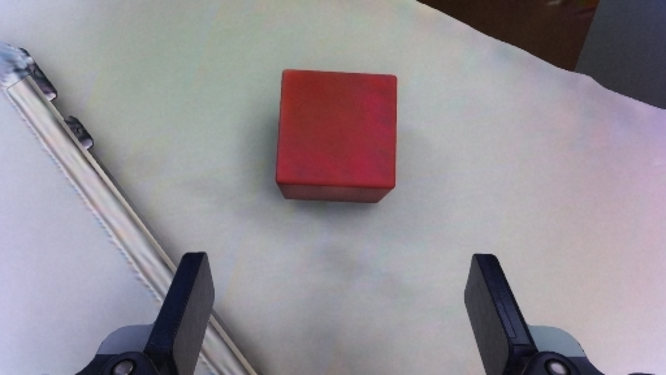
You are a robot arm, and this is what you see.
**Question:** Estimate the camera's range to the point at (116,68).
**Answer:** Approximately 0.238 meters

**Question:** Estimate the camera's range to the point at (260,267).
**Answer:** Approximately 0.223 meters

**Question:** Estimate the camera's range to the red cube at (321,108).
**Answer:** Approximately 0.186 meters

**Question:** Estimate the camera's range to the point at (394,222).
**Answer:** Approximately 0.230 meters

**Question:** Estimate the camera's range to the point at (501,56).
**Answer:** Approximately 0.248 meters

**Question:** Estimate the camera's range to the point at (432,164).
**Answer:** Approximately 0.236 meters

